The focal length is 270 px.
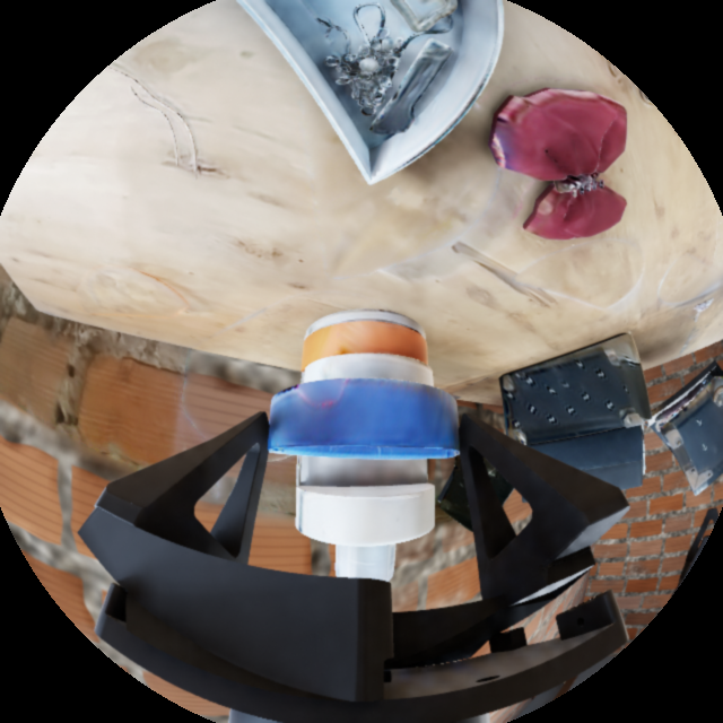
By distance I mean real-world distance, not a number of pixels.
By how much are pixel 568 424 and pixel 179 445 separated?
0.398 metres

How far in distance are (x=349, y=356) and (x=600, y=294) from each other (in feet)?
0.612

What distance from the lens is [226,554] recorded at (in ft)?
0.217

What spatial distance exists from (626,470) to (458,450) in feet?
0.787

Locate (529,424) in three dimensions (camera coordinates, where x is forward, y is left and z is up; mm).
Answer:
(255, -188, -70)

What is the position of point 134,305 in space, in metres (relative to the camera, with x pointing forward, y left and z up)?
(0.158, 0.181, 0.045)

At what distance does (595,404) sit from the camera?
192mm

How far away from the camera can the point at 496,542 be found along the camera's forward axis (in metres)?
0.076

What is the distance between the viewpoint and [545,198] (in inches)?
2.94

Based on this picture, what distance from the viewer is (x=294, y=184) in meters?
0.086

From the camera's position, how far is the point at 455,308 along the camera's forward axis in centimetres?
17.3

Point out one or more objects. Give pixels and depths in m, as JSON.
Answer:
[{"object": "dark red bow", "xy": [550, 137], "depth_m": 0.047}]

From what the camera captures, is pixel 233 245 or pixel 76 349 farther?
pixel 76 349

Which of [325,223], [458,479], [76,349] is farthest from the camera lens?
[458,479]

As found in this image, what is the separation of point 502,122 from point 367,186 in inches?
2.20

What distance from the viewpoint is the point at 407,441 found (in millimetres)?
89

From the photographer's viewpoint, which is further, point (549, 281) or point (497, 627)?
point (549, 281)

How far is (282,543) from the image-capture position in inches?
9.51
